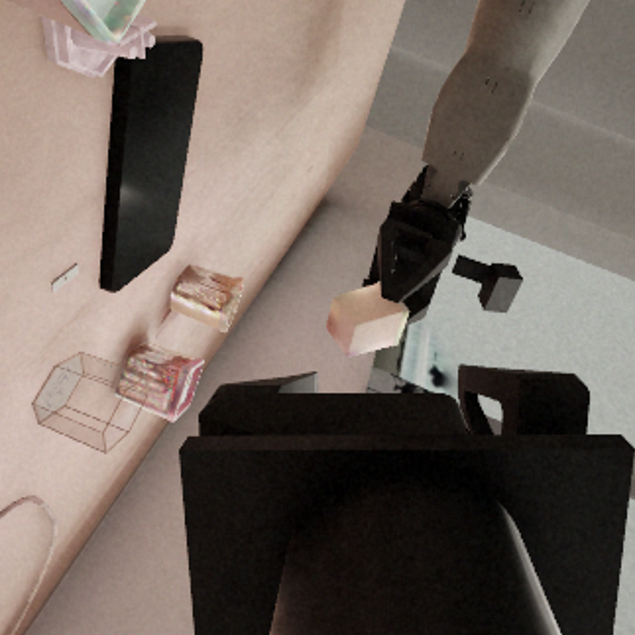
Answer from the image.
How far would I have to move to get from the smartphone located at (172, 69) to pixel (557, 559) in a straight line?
27.0 cm

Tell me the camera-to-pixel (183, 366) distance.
38.4 cm

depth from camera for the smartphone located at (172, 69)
25.0 cm

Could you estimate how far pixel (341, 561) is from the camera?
9.2 cm

